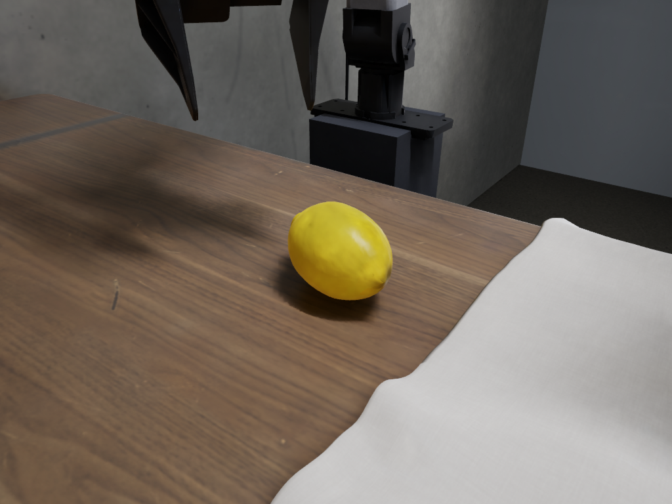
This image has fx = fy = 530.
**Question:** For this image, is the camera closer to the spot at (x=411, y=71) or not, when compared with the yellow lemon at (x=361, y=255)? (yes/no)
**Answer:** no

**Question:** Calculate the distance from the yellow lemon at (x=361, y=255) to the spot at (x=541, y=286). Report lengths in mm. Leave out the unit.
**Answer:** 135

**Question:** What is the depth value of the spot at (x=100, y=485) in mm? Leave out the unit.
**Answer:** 227

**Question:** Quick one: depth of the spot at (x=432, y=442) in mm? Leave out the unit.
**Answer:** 233

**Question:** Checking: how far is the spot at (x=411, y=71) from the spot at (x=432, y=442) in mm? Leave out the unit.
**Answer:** 1687

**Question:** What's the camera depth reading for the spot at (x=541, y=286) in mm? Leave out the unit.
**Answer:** 359

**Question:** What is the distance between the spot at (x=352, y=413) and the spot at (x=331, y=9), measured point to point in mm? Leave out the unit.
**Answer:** 1290

